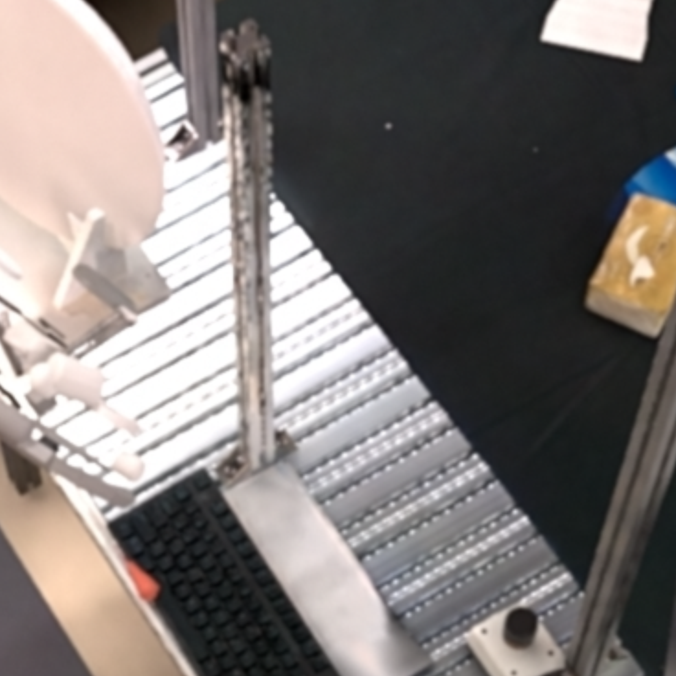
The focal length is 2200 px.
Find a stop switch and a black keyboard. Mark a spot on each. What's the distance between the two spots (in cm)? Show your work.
Stop switch: at (507, 653), depth ≈ 229.8 cm
Black keyboard: at (212, 610), depth ≈ 236.7 cm
Offset across the image ≈ 30.9 cm
Depth offset = 236.7 - 229.8 = 6.9 cm
Distance = √(offset across the image² + depth offset²) = √(30.9² + 6.9²) = 31.7 cm
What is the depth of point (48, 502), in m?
3.278
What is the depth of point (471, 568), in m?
2.402
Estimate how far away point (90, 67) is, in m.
2.213
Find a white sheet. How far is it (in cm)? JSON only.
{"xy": [618, 30], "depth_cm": 263.8}
